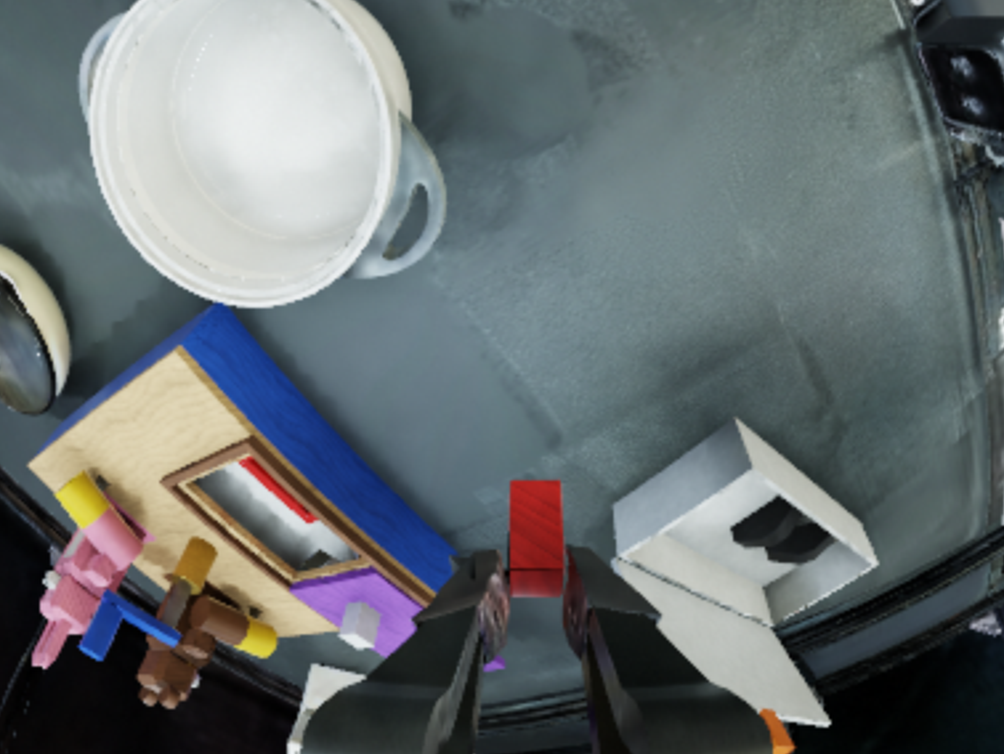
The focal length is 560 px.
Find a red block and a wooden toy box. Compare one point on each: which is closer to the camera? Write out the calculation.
Red block: pixel (535, 511), depth ≈ 14.1 cm
Wooden toy box: pixel (253, 529), depth ≈ 31.7 cm
Comparison: 14.1 < 31.7
Closer: red block
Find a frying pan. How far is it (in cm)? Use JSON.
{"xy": [19, 274], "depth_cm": 21.8}
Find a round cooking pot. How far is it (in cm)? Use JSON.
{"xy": [192, 94], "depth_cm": 19.4}
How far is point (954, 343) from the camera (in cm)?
24.9
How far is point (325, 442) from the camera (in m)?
0.277
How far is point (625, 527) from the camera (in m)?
0.290
